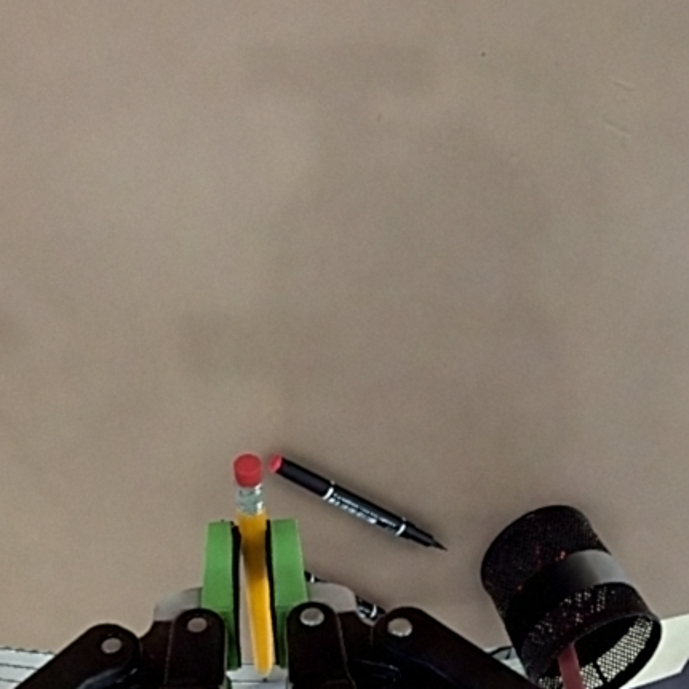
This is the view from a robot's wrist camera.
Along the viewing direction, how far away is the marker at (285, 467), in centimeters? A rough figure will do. It's about 29 cm away.
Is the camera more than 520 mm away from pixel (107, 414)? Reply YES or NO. NO.
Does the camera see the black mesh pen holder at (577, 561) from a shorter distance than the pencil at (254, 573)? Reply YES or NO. NO.
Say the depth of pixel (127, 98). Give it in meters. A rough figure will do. That's 0.23 m.
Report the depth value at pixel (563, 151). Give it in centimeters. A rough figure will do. Looks like 27 cm.
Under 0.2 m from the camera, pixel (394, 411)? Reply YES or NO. NO.
